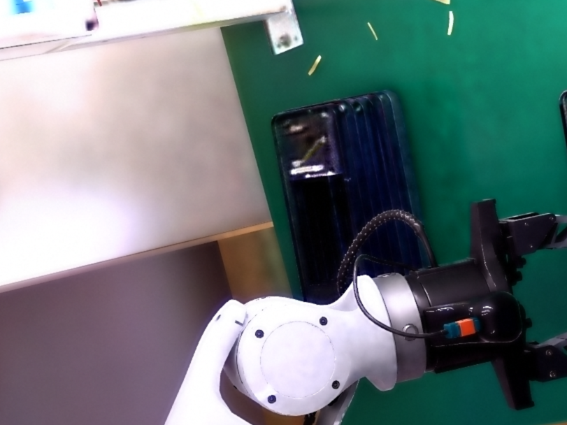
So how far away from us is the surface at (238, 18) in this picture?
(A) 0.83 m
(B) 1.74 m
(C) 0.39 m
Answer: (B)
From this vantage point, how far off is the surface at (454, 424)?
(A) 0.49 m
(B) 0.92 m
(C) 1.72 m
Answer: (C)
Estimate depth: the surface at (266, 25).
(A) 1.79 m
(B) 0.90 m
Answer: (A)
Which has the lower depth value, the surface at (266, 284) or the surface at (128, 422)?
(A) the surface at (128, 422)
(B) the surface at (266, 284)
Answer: (B)
